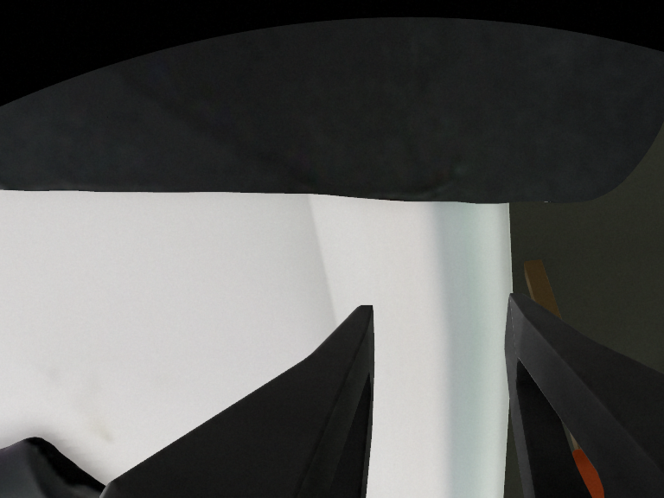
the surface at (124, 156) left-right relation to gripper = Left.
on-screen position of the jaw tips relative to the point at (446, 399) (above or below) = Above.
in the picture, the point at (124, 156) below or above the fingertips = Above.
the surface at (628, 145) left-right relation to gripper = Right.
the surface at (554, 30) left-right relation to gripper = Right.
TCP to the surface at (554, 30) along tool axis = 7.4 centimeters.
